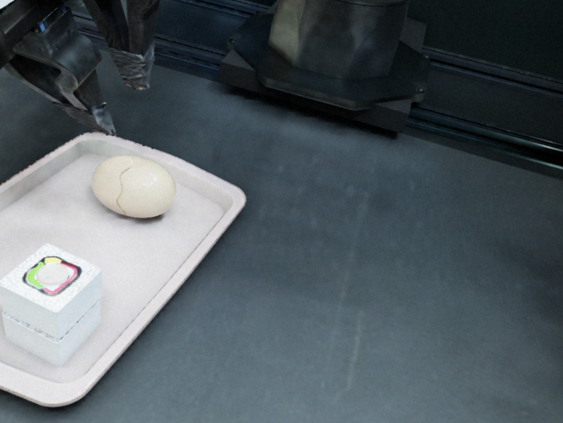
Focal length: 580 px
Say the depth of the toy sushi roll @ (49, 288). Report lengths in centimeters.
28.9
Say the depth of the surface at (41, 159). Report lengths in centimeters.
42.5
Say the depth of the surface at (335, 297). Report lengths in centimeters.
38.7
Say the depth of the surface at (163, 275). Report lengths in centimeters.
37.1
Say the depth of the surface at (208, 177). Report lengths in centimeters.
44.5
